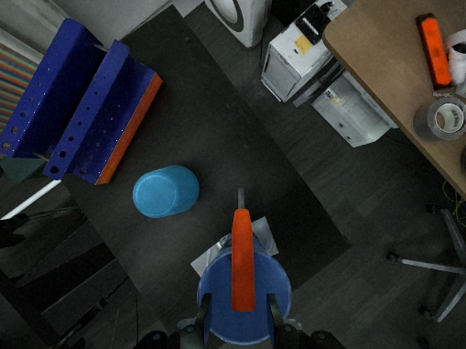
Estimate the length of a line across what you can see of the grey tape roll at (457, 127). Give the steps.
Physical size ≈ 11.0 cm
Edges: (436, 100), (446, 140)
Apparent size = √((446 − 436)² + (140 − 100)²) = 41 px
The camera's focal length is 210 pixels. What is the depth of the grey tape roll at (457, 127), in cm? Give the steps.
Depth = focal length × physical size / apparent size = 210 × 11.0 / 41 = 56.3 cm
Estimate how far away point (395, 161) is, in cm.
131.5
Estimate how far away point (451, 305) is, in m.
1.156
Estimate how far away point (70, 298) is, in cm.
99.2
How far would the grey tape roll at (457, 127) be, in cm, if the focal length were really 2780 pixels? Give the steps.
Depth = focal length × physical size / apparent size = 2780 × 11.0 / 41 = 745.9 cm
